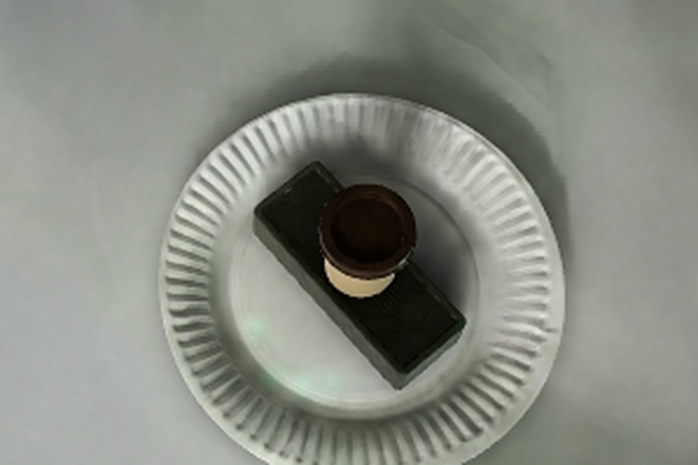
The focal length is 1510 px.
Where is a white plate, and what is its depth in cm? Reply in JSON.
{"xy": [341, 419], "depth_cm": 82.0}
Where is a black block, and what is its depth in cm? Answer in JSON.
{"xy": [381, 335], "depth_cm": 80.5}
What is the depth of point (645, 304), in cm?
85.5
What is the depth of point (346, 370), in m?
0.829
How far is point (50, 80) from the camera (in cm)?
88.7
